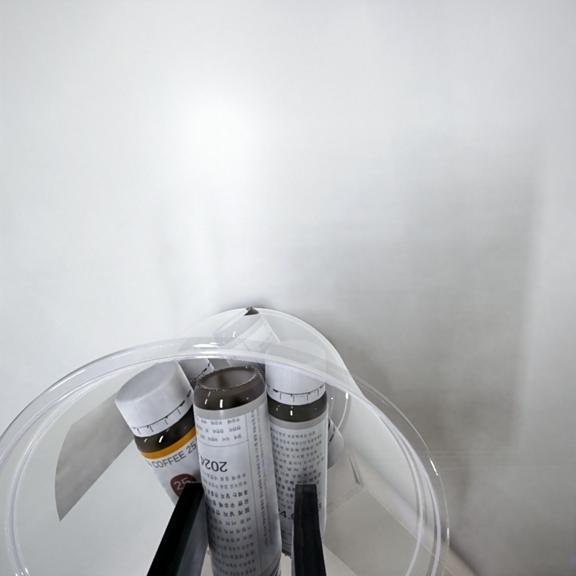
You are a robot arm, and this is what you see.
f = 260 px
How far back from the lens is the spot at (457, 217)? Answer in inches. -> approximately 4.6 in
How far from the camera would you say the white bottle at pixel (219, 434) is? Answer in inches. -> approximately 2.9 in
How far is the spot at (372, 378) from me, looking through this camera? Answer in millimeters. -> approximately 133 mm
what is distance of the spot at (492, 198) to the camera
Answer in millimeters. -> approximately 116 mm
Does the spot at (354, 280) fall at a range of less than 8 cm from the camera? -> nope
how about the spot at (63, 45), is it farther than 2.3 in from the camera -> yep
